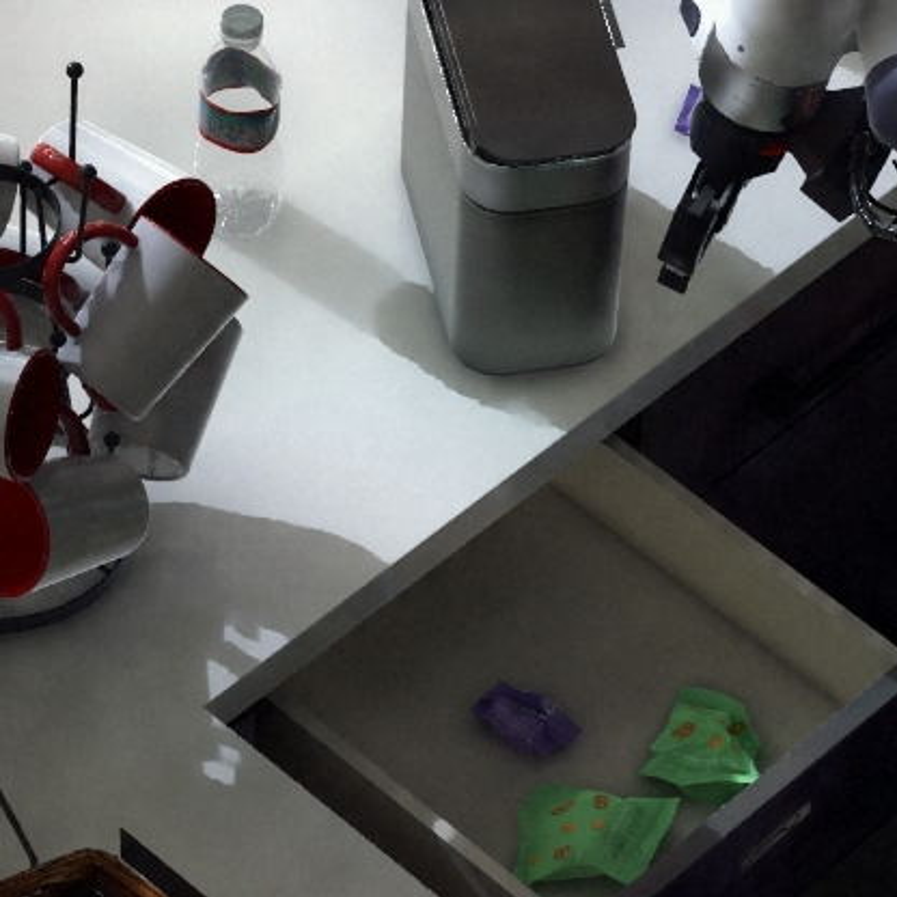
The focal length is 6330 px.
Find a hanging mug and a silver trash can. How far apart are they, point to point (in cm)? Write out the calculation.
Hanging mug: at (158, 300), depth: about 412.7 cm
Silver trash can: at (561, 264), depth: about 443.1 cm
Gap in the image plane: about 25.3 cm
Depth gap = 443.1 - 412.7 = 30.4 cm
Distance = sqrt(gap in the image plane^2 + depth gap^2) = sqrt(25.3^2 + 30.4^2) = 39.6 cm
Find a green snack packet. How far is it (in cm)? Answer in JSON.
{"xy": [699, 736], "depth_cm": 449.5}
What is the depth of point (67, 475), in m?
4.18
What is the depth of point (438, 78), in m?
4.41
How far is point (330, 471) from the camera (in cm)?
444.0
